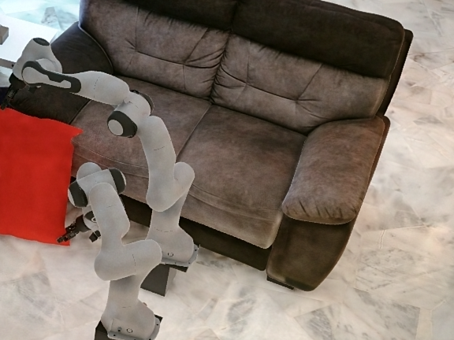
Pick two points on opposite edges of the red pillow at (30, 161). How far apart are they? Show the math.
Real size ≈ 53.6 cm
Edges: (22, 238), (35, 117)
Size in pixels = √((35 - 22)² + (238 - 117)²) = 122 px
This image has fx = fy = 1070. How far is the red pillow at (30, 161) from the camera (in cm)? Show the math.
Distance from the camera = focal length · real size / size in pixels = 1070 · 53.6 / 122 = 470.1 cm
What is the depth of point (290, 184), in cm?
434.7
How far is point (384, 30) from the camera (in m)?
4.402
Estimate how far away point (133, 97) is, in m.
4.028
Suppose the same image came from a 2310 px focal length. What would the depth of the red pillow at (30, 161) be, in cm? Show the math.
Distance from the camera = focal length · real size / size in pixels = 2310 · 53.6 / 122 = 1014.9 cm
